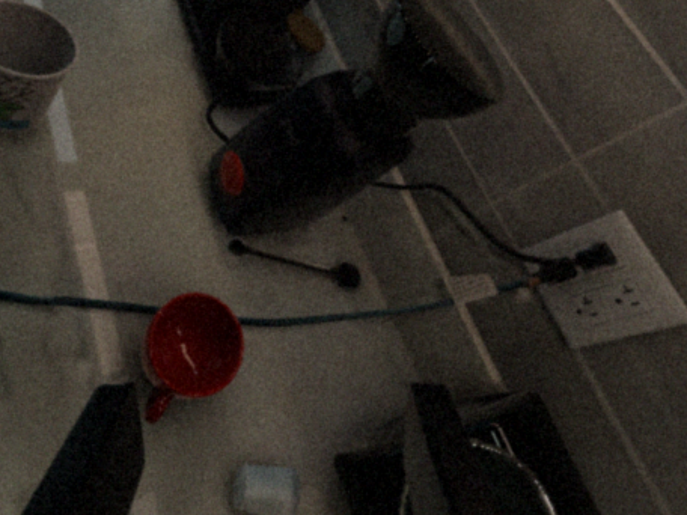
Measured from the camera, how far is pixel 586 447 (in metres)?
0.549

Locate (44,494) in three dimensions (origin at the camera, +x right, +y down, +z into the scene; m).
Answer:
(-0.044, 0.034, 0.064)

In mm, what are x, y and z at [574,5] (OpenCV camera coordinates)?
(237, -266, 455)

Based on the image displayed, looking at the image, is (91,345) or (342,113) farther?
(342,113)

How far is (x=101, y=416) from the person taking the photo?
3.05 inches

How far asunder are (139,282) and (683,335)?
52.9 centimetres

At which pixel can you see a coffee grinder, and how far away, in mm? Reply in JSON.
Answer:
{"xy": [311, 118], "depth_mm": 449}

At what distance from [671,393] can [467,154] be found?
12.24 inches

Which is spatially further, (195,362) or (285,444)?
(285,444)

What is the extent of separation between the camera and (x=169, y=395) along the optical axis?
1.231 ft

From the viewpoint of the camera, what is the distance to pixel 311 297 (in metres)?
0.587

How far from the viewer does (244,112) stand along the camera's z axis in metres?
0.632

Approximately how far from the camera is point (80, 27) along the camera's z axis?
49.4 centimetres

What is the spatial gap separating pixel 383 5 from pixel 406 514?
0.607 metres

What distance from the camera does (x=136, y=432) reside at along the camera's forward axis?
0.291 feet

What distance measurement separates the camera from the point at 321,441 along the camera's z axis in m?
0.523

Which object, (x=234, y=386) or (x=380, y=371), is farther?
(x=380, y=371)

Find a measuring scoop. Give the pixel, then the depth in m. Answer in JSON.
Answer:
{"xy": [235, 244], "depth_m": 0.518}

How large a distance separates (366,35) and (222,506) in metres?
0.616
